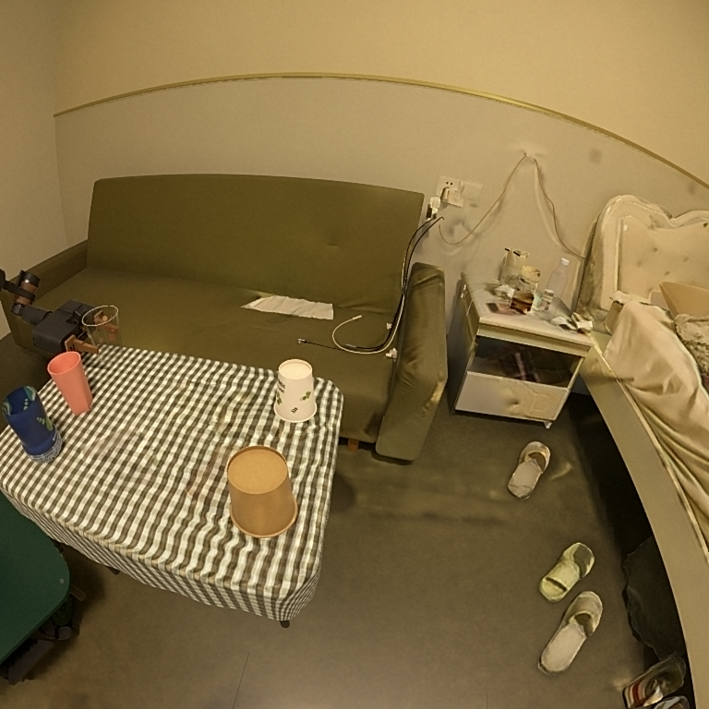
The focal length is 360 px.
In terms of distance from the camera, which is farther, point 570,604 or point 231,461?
point 570,604

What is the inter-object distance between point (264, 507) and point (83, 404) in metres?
0.41

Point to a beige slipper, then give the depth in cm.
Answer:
[526,483], 106.1 cm

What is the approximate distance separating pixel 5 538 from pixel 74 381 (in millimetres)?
457

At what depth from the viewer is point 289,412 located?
1.873ft

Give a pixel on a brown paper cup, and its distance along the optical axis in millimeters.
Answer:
[269,503], 376 millimeters

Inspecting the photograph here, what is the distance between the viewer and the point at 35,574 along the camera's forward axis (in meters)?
0.42

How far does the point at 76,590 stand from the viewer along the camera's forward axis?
463 mm

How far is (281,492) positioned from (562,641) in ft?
2.85

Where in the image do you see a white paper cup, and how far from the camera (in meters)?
(289,409), 0.568 meters

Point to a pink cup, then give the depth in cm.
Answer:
[68,366], 50.7 cm

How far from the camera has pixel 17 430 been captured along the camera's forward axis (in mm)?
358

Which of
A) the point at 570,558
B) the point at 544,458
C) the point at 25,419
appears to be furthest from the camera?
the point at 544,458

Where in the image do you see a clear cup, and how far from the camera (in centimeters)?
(104, 318), 59.8 centimeters

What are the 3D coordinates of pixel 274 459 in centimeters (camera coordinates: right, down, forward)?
(-9.5, 12.4, 41.3)

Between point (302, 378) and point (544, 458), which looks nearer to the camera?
point (302, 378)

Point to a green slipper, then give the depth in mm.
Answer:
[566, 575], 775 mm

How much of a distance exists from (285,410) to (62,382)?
38.8 centimetres

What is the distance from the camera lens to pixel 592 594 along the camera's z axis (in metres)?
0.71

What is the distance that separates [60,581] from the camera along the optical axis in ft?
1.43

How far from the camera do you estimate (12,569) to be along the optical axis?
1.335 feet

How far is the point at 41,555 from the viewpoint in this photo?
0.46m

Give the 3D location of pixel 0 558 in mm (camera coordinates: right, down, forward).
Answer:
(-739, 427, 410)
